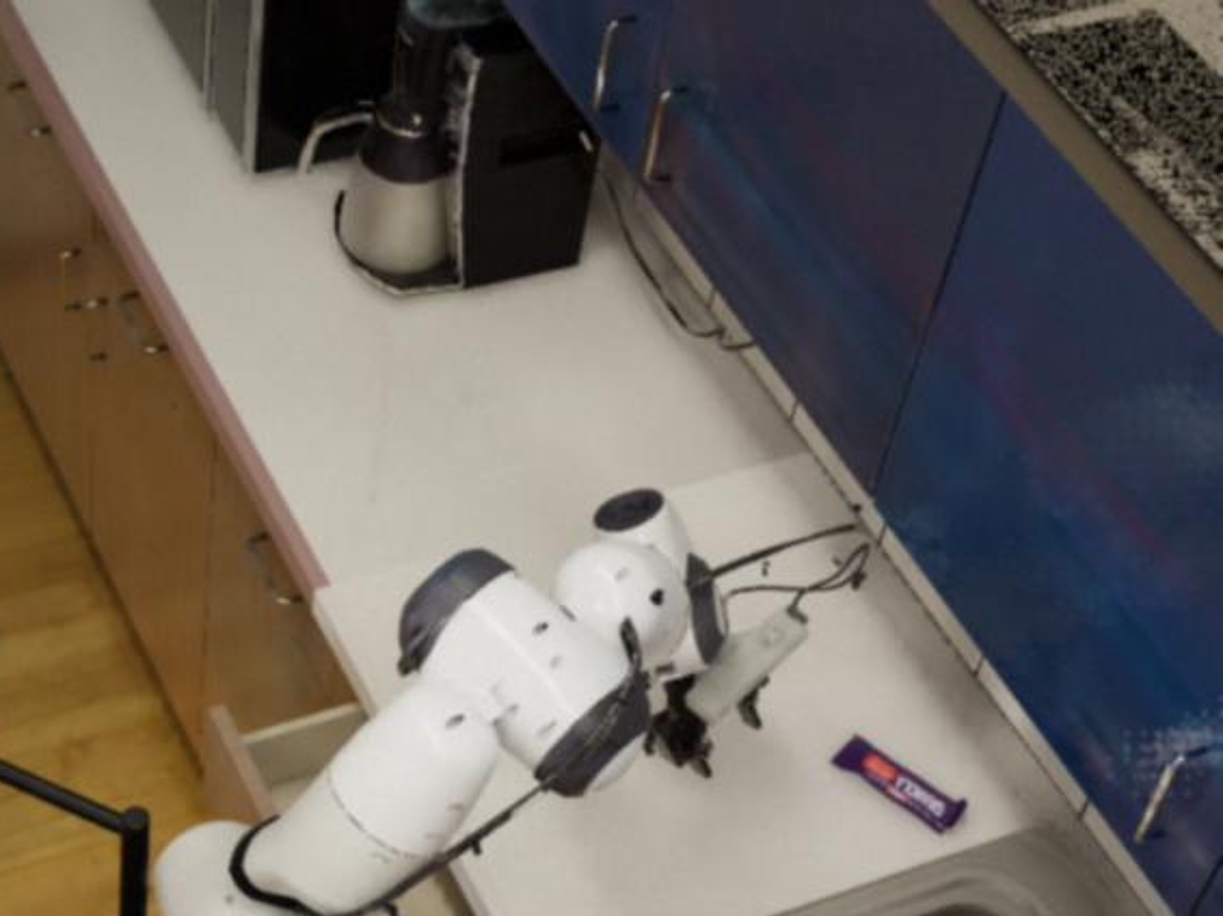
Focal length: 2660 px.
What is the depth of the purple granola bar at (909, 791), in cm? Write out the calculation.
Physical span ≈ 14.3 cm
Edge pixels: (838, 749), (958, 820)
Apparent span = sqrt((958 - 838)^2 + (820 - 749)^2) = 139 px
Depth = focal length * physical span / apparent span = 2660 * 14.3 / 139 = 273.7 cm
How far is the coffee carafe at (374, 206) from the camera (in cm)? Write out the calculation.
Physical span ≈ 20.6 cm
Edge pixels: (363, 101), (381, 269)
Apparent span = sqrt((381 - 363)^2 + (269 - 101)^2) = 169 px
Depth = focal length * physical span / apparent span = 2660 * 20.6 / 169 = 324.2 cm
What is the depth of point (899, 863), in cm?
270.4
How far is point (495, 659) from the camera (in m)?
2.03
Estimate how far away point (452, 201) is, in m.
3.11
